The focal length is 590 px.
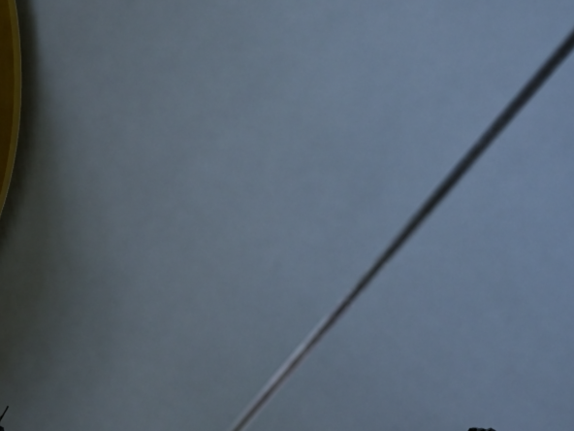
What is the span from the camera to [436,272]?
211 millimetres

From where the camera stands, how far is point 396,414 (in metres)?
0.23

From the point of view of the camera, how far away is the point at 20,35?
21.3 centimetres

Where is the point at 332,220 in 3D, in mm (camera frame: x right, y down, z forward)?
(16, 2, 212)

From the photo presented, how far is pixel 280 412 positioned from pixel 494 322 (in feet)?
0.29

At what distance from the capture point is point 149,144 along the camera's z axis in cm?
21.5

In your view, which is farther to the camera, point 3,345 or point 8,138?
point 3,345

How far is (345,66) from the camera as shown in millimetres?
199

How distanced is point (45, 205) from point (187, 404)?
0.10 m

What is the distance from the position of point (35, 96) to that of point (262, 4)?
0.09 meters

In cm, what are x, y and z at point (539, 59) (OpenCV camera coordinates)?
(8.1, -5.0, 19.0)

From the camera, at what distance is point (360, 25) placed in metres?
0.20

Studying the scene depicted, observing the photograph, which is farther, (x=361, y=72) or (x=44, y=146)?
(x=44, y=146)

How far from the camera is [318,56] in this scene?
0.20 meters

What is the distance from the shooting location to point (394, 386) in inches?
8.77

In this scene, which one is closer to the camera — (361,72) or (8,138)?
(361,72)

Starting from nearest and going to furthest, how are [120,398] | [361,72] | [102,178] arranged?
1. [361,72]
2. [102,178]
3. [120,398]

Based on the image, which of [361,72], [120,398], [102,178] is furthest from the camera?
[120,398]

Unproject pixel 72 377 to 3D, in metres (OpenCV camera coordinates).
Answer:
(-0.089, 0.066, 0.242)

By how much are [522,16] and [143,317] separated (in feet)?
0.57

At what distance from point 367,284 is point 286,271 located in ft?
0.10

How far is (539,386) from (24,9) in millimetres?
230

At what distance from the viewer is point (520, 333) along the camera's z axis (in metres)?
0.21
